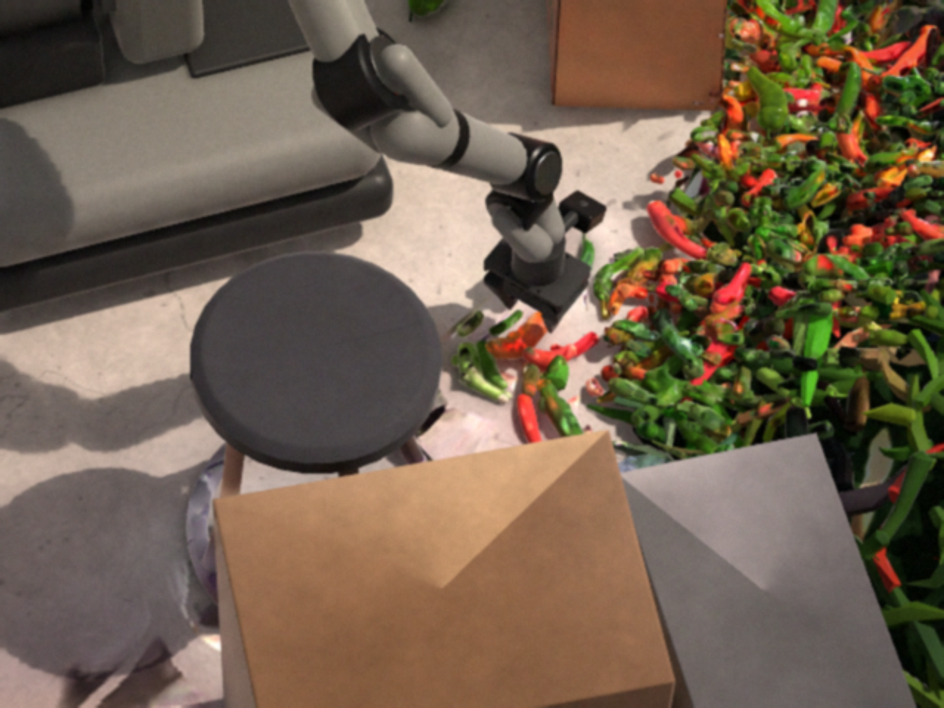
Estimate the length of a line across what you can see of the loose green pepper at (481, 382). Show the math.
Actual size ~ 7.3 cm
Edges: (457, 350), (496, 401)
Size in the image = sqrt((496 - 457)**2 + (401 - 350)**2) = 64 px
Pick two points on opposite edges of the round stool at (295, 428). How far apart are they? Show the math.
Actual size ~ 20.0 cm
Edges: (212, 426), (417, 431)
Size in the image = sqrt((417 - 212)**2 + (431 - 426)**2) = 205 px
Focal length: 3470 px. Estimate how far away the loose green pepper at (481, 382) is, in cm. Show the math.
Distance = focal length * actual size / size in the image = 3470 * 7.3 / 64 = 395.8 cm
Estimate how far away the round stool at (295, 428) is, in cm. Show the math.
Distance = focal length * actual size / size in the image = 3470 * 20.0 / 205 = 338.5 cm
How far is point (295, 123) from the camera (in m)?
3.787
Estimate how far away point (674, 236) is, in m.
3.912
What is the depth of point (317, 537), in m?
3.252
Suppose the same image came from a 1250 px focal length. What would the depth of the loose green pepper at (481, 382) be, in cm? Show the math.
Distance = focal length * actual size / size in the image = 1250 * 7.3 / 64 = 142.6 cm
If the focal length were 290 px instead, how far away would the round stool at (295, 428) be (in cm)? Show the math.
Distance = focal length * actual size / size in the image = 290 * 20.0 / 205 = 28.3 cm
